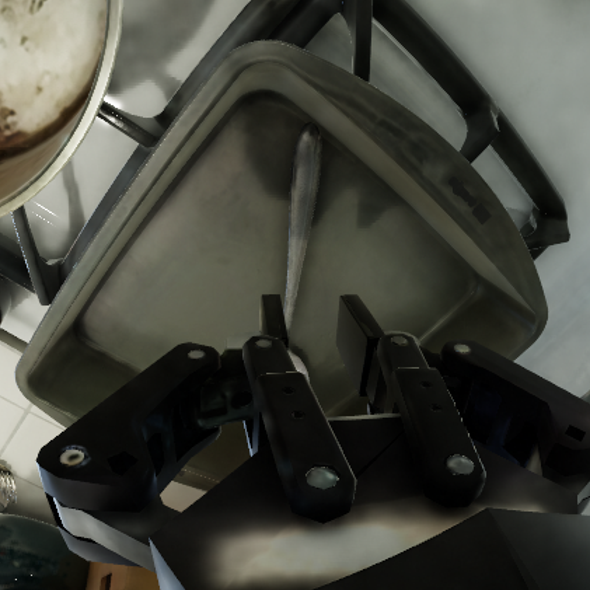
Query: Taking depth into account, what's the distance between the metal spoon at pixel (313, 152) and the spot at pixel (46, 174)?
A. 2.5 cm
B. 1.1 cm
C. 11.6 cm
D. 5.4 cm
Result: C
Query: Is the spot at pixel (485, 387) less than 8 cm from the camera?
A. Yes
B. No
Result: B
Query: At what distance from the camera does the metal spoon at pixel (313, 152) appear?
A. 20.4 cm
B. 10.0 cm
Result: A
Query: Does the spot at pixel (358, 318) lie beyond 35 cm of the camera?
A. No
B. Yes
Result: A
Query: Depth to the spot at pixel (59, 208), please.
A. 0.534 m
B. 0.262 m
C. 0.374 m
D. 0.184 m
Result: B
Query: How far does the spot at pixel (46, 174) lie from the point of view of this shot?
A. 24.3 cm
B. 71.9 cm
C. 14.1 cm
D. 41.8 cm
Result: C
